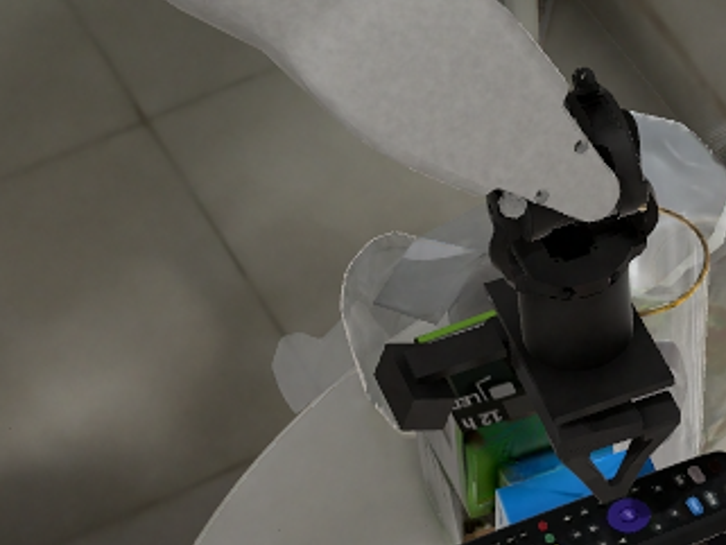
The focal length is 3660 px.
Question: depth of the black remote at <586, 530>
Measure in feet. A rough figure will do.
Answer: 7 feet

Question: Quick one: the point at <652, 376> nearer the lens than the point at <105, 444>?
(a) Yes
(b) No
Answer: a

Question: Tell me how far it is between the black remote at <586, 530> and the point at <292, 136>.
(a) 2 feet
(b) 3 feet
(c) 5 feet
Answer: c

Question: From where the camera stands, is the point at <385, 209> or the point at <439, 453> closer?
(a) the point at <385, 209>
(b) the point at <439, 453>
Answer: b

Question: The point at <652, 376> and the point at <279, 231>: distance?
(a) 5 feet
(b) 11 feet
Answer: a

Question: Under 17 feet from the camera, the point at <292, 136>?
(a) No
(b) Yes
Answer: b

Question: Quick one: depth of the point at <279, 231>?
(a) 4 feet
(b) 11 feet
(c) 6 feet
(d) 8 feet
Answer: b

Question: Guess how far the point at <405, 87> is from the lens.
(a) 6 feet
(b) 3 feet
Answer: a

